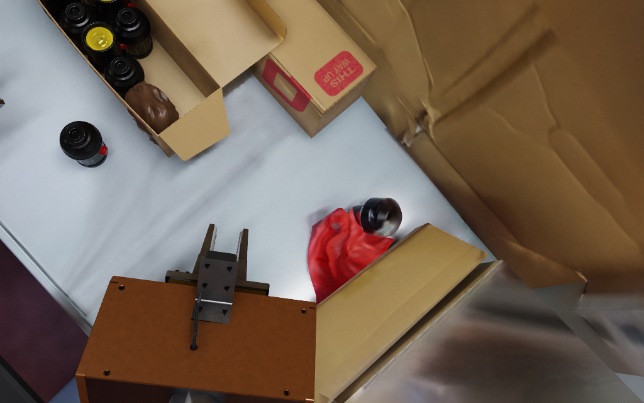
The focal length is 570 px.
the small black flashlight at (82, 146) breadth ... 4 cm
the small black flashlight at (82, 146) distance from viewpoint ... 56 cm
